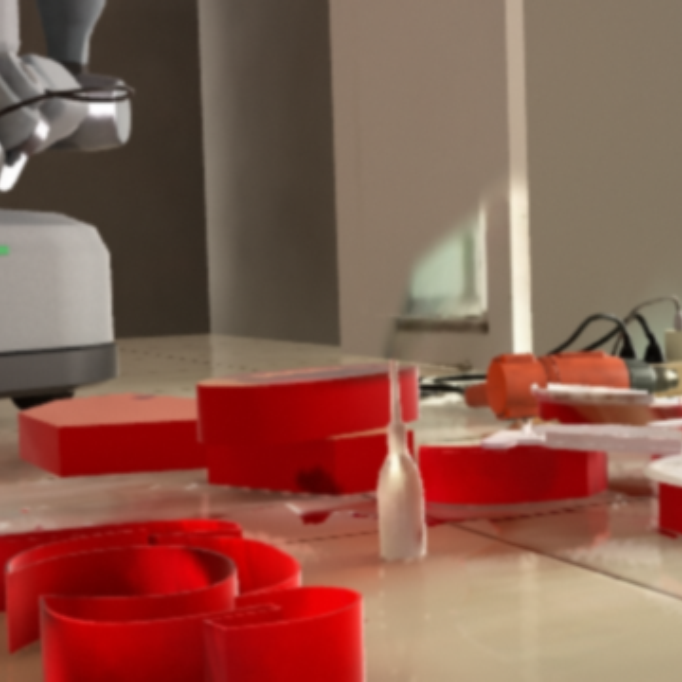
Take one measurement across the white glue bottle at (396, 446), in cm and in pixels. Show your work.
Real span ≈ 12.4 cm
Edge pixels: (392, 360), (403, 558)
Span in pixels = √((403 − 392)² + (558 − 360)²) = 198 px
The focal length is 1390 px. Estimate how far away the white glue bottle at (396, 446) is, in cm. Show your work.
Depth = focal length × real span ÷ span in pixels = 1390 × 12.4 ÷ 198 = 87.1 cm
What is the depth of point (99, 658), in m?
0.574
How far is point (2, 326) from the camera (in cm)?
158.1
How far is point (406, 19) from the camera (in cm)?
252.9
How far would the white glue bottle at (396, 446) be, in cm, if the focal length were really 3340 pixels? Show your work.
Depth = focal length × real span ÷ span in pixels = 3340 × 12.4 ÷ 198 = 209.2 cm
